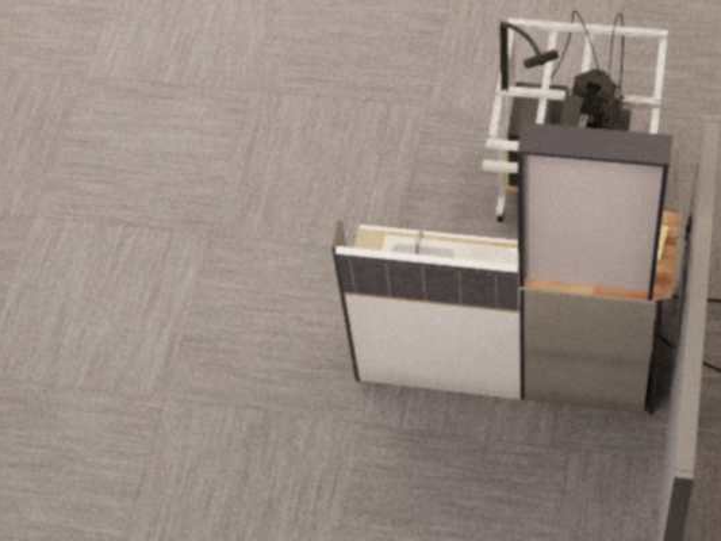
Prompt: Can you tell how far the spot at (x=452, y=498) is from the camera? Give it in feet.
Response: 14.5

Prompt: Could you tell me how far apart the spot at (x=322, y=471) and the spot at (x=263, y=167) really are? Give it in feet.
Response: 3.7

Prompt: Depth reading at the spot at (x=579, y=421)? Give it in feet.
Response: 14.9

